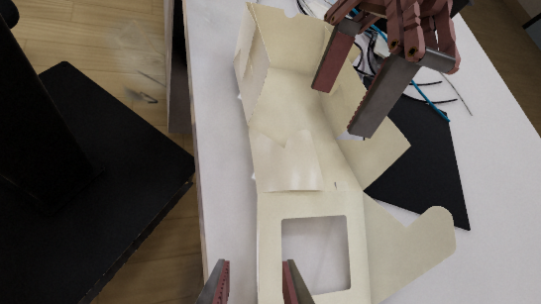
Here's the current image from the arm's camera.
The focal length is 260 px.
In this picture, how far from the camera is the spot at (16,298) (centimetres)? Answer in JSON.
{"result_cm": 55}
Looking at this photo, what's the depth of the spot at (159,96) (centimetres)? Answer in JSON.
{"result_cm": 126}
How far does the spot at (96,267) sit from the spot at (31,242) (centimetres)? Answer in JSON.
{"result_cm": 16}
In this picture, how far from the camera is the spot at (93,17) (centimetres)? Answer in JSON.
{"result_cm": 132}
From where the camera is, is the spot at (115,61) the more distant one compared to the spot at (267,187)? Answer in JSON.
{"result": true}
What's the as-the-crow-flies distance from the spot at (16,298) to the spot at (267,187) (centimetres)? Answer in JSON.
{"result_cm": 70}
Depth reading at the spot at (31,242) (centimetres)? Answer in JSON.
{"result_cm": 60}
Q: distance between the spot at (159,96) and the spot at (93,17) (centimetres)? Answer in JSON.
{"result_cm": 57}
